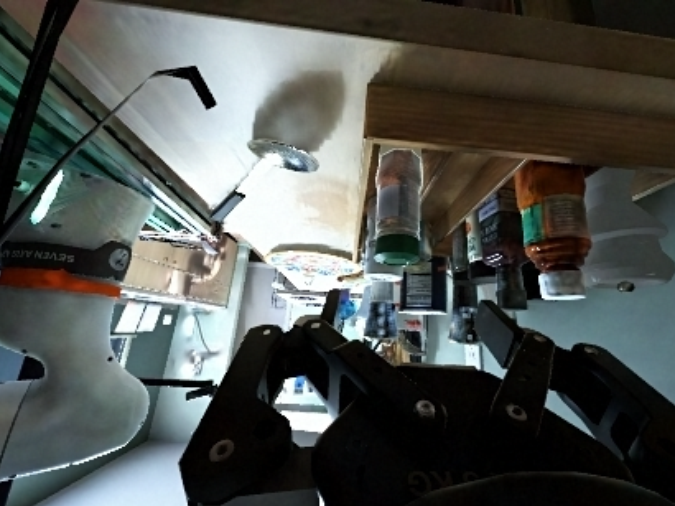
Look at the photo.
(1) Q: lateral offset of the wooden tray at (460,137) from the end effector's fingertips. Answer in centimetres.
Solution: I'd say 4.4 centimetres right.
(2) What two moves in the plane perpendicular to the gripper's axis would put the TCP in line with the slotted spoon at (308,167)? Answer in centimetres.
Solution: It's 8.6 centimetres left and 8.7 centimetres up.
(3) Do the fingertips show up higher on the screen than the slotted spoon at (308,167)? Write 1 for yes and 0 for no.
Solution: 0.
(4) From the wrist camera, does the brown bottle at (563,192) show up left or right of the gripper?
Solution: Right, I think.
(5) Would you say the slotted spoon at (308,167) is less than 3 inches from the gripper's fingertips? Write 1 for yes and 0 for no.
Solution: 0
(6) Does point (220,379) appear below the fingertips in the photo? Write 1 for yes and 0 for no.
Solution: 1.
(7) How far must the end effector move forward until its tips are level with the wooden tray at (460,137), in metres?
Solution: Looks like 0.055 metres.
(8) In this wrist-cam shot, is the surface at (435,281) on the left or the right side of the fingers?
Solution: Right!
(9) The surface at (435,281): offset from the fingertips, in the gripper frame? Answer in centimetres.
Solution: It's 9.5 centimetres right, 9.2 centimetres down and 24.8 centimetres forward in the gripper's frame.
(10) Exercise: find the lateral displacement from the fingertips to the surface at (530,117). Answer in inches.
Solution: Should be 4.1 inches right.
